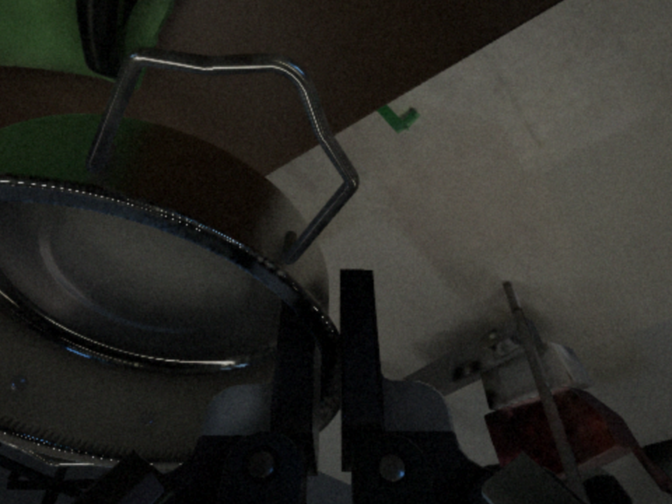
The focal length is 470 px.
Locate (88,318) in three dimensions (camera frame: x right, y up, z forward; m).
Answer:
(-0.070, -0.019, 0.134)

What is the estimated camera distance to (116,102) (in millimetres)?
62

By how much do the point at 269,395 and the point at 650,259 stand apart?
56.45 inches

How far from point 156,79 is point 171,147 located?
0.346ft

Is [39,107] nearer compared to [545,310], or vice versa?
[39,107]

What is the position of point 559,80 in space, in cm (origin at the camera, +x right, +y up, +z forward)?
(42.9, 32.9, 90.2)

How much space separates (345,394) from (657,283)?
152.0 centimetres

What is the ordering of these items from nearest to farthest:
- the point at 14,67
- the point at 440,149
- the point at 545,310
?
the point at 14,67, the point at 440,149, the point at 545,310

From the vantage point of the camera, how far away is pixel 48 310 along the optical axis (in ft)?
0.433

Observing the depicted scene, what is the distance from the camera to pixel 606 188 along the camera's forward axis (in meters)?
1.081

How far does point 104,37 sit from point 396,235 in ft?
3.514

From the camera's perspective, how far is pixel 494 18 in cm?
15.7

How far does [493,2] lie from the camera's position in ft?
0.504

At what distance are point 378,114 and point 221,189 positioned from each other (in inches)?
36.17

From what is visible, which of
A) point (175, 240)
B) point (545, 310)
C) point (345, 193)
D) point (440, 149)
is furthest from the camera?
point (545, 310)

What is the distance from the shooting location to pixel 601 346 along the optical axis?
1.528 metres

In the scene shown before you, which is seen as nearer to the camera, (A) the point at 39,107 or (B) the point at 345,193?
(B) the point at 345,193

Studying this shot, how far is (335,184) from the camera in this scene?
108.0 centimetres

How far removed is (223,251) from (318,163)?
0.987m

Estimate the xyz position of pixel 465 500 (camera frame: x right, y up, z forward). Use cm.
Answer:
(2.0, -3.8, 7.2)

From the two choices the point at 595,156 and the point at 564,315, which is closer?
the point at 595,156

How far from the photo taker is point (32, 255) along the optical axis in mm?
117

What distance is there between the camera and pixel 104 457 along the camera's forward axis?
0.419ft
